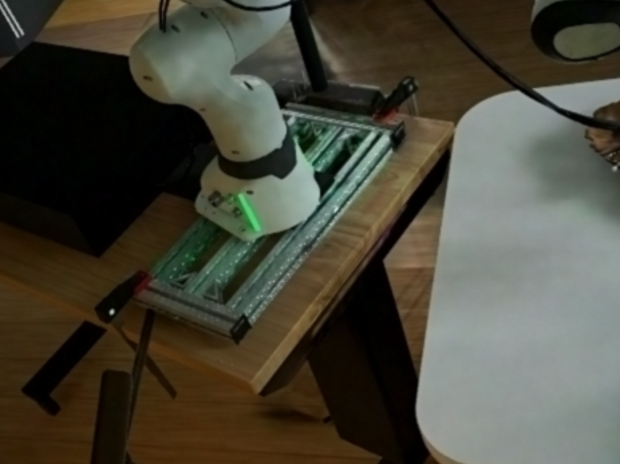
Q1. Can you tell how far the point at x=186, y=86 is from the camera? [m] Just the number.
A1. 1.23

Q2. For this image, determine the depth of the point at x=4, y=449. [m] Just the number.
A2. 2.37

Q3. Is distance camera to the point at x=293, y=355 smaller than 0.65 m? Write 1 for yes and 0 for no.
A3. 0

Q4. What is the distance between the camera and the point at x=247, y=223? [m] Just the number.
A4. 1.46

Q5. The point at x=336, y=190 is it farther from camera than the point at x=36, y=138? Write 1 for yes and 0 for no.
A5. 0

